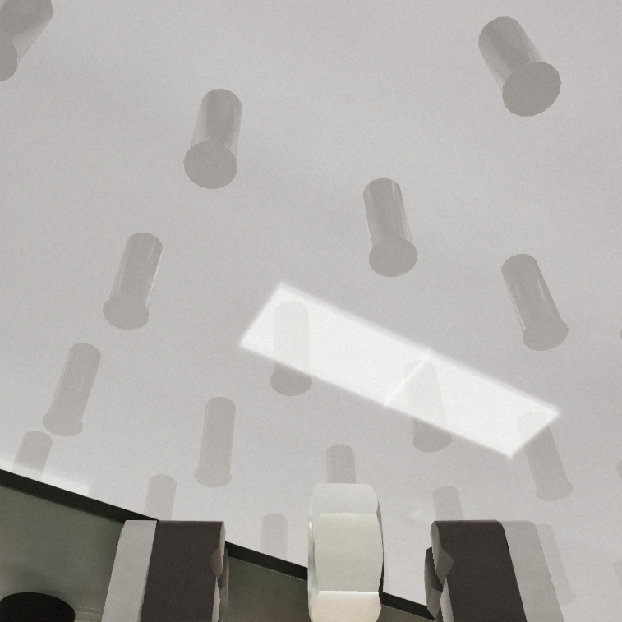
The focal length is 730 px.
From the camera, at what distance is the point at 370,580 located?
0.342ft

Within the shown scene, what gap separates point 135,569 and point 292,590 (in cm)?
4.2

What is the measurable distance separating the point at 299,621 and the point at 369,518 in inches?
1.84

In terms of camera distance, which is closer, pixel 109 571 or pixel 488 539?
pixel 488 539

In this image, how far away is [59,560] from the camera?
12.7cm

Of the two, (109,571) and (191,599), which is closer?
(191,599)

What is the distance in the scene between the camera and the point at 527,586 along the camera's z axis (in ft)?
0.326

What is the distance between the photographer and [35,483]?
0.382 ft

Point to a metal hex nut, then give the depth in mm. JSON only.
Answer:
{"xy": [343, 520], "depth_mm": 107}

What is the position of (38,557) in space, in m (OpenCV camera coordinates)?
(-0.047, 0.043, 0.126)

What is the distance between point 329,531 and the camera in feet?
0.348

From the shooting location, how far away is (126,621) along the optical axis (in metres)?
0.095

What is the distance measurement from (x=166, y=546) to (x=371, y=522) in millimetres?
30

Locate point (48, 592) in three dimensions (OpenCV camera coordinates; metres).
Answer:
(-0.048, 0.052, 0.133)

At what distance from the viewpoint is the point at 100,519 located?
4.70 inches

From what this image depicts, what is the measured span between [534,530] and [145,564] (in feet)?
0.182

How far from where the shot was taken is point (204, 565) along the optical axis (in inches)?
3.99
